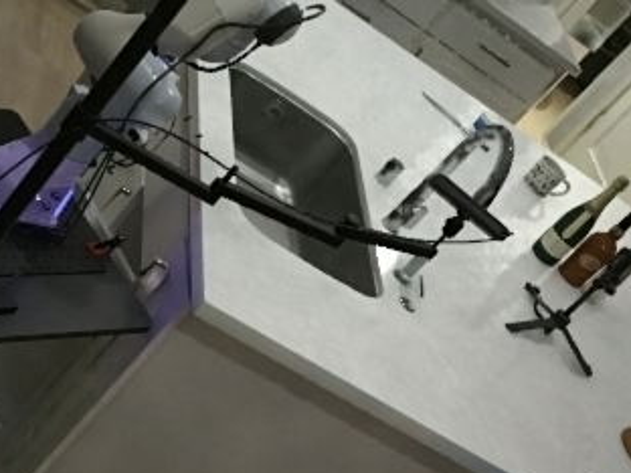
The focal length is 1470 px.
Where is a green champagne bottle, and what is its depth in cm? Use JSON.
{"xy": [545, 245], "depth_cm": 400.6}
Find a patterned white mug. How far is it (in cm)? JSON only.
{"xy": [545, 176], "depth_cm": 435.9}
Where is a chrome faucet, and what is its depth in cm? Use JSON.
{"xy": [449, 162], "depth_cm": 340.4}
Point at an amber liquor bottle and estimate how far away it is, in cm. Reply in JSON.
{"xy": [593, 263], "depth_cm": 399.7}
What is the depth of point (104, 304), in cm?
286.8
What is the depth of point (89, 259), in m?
2.927
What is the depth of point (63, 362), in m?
3.240
